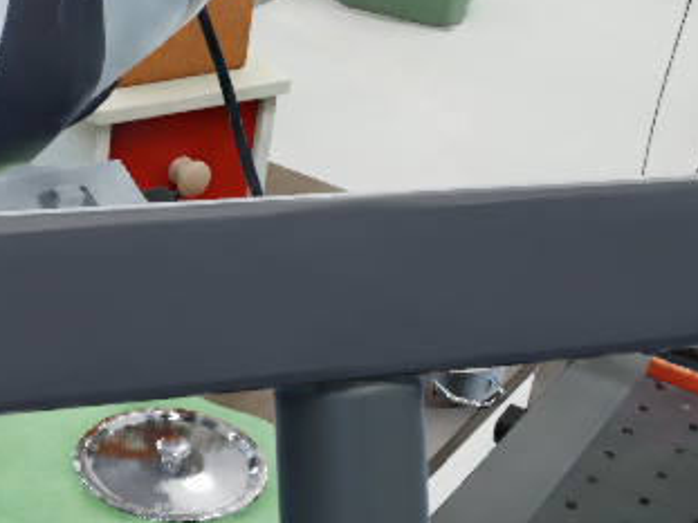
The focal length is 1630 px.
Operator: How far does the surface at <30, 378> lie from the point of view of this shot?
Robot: 24.2cm
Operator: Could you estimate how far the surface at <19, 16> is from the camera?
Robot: 42.7cm
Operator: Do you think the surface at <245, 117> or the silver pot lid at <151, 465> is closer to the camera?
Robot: the silver pot lid at <151, 465>
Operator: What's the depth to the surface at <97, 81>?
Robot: 46.8cm
